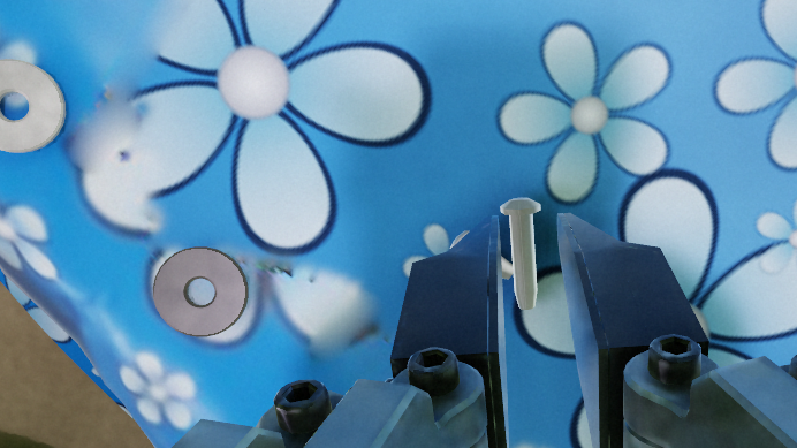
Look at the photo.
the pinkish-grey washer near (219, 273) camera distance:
14.5cm.
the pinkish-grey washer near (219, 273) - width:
1.9cm.
